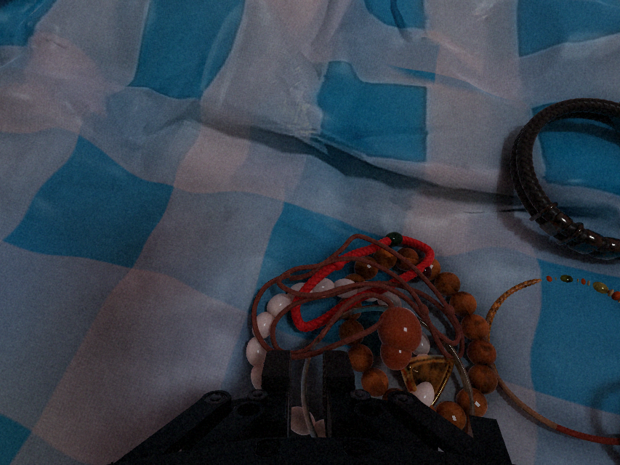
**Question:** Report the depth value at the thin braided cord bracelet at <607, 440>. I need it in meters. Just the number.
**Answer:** 0.119

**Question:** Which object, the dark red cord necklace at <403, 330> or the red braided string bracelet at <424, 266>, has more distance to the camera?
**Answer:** red braided string bracelet

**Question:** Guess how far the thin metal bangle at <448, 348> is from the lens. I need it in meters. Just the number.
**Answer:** 0.142

